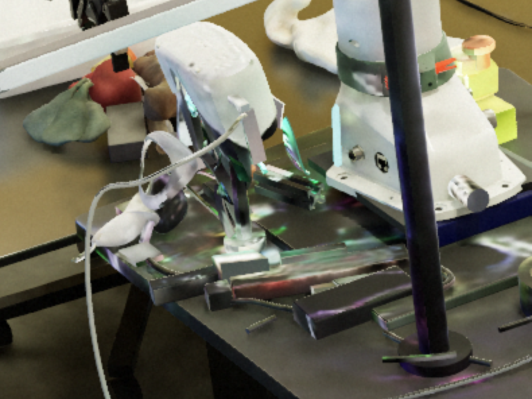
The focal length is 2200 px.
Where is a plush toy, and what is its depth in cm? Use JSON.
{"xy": [98, 85], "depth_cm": 293.2}
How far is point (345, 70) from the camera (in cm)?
232.3
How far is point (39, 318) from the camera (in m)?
3.98
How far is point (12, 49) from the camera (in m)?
3.03
